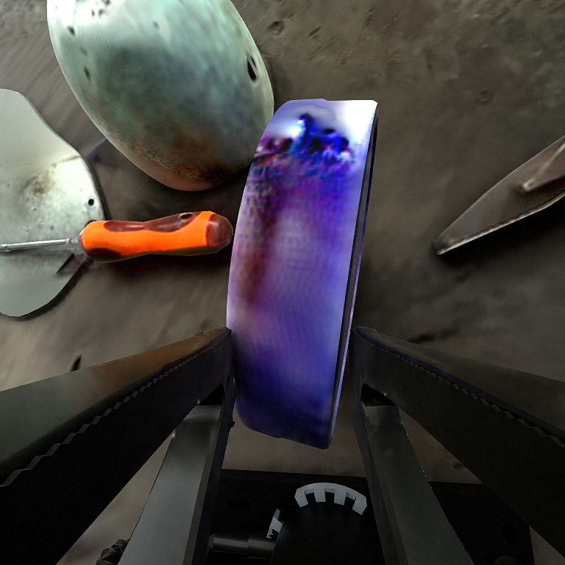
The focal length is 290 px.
* **d_depth(the orange screwdriver seen at (170, 240), point (124, 428)) (cm):** 16.4
* **3D distance between the orange screwdriver seen at (170, 240) and point (124, 428) (cm):** 17.9
* **deeper of point (158, 9) and point (245, 538):** point (245, 538)
* **deeper of point (396, 460) and point (437, 130):** point (437, 130)
* **range to point (187, 117) (cm):** 15.5
* **point (544, 142) ↔ point (158, 9) distance (cm):** 21.6
